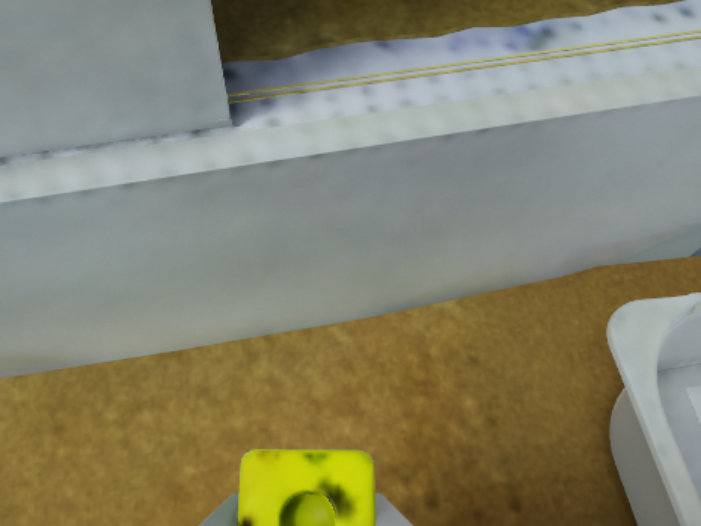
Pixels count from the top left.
range to the spot at x=572, y=520 ... 44.3 centimetres
the spot at x=76, y=160 depth value ... 27.0 centimetres
nearer to lens (the spot at x=522, y=9 / the spot at x=270, y=285) ... The spot at x=522, y=9
distant one of the spot at x=190, y=127, the spot at x=400, y=489 ... The spot at x=400, y=489
Euclidean the spot at x=190, y=127–the spot at x=76, y=160 ... 5.1 centimetres
